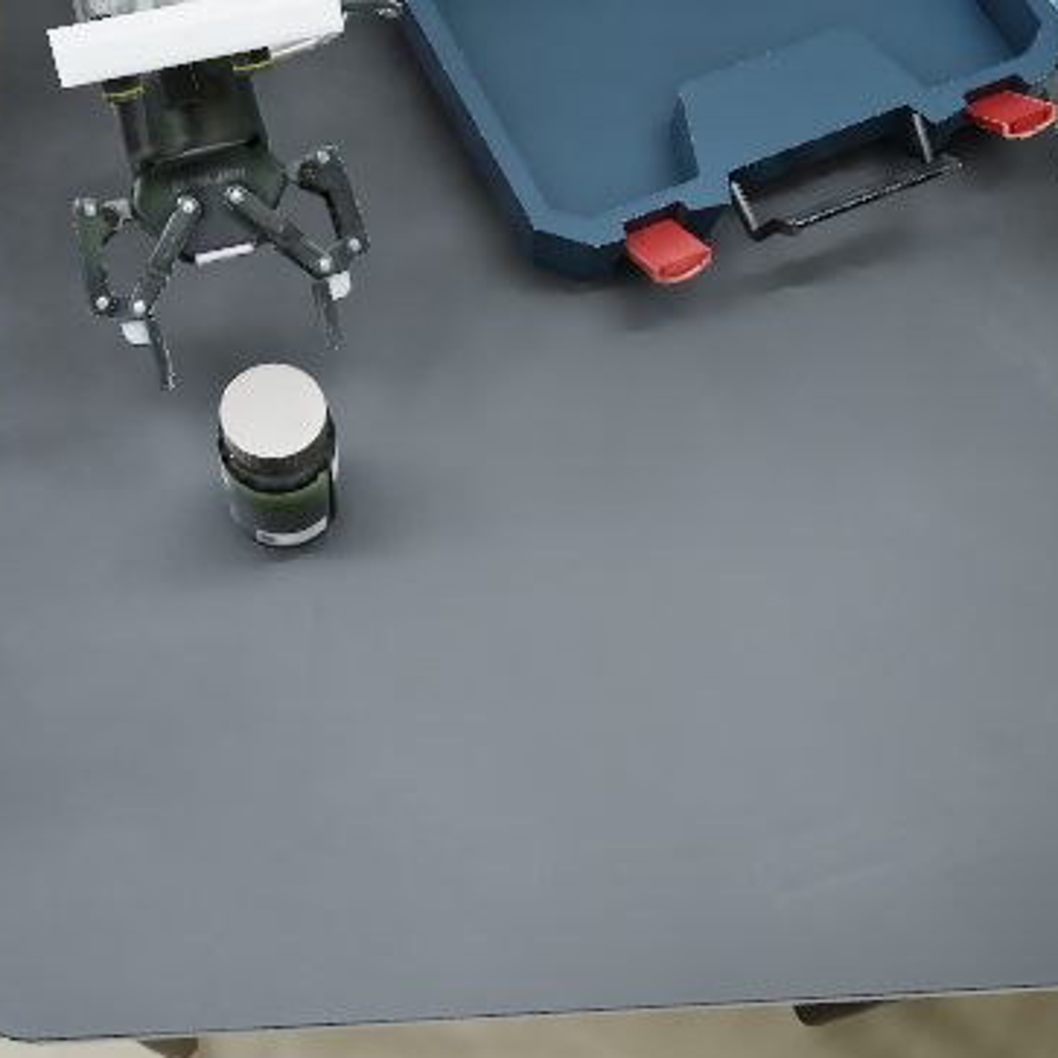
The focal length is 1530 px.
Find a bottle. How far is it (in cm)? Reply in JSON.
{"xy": [284, 508], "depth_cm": 82.3}
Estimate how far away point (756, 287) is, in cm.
95.0
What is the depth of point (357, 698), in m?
0.85
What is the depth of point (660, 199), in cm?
91.5
